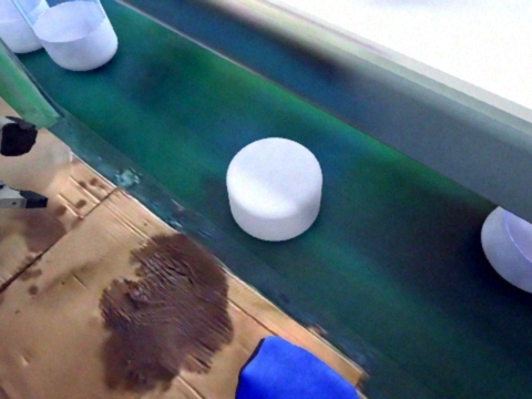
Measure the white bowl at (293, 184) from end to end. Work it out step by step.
Actual size ≈ 17.0 cm
Edges: (274, 137), (274, 240)
Size in pixels = 240 − 137 = 103 px
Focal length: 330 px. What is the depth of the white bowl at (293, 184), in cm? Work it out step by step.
Distance = focal length × actual size ÷ size in pixels = 330 × 17.0 ÷ 103 = 54.5 cm
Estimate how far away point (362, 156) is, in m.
0.629
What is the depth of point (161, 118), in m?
0.684
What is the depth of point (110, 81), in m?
0.741
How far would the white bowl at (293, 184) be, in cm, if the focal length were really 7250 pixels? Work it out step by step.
Distance = focal length × actual size ÷ size in pixels = 7250 × 17.0 ÷ 103 = 1196.6 cm
